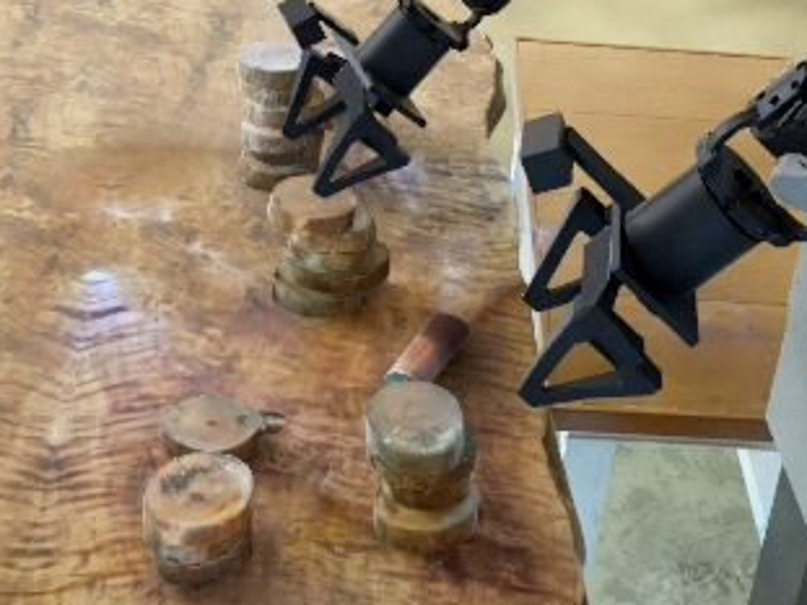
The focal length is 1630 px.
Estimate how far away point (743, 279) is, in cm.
210.5
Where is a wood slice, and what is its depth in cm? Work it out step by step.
Location: (426, 429)
Edge pixels: (365, 427), (461, 427)
Span in the image = 461 − 365 = 96 px
Actual span ≈ 6.9 cm
Distance = focal length × actual span ÷ span in the image = 1630 × 6.9 ÷ 96 = 117.2 cm
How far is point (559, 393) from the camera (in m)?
0.91
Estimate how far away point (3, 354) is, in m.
1.32
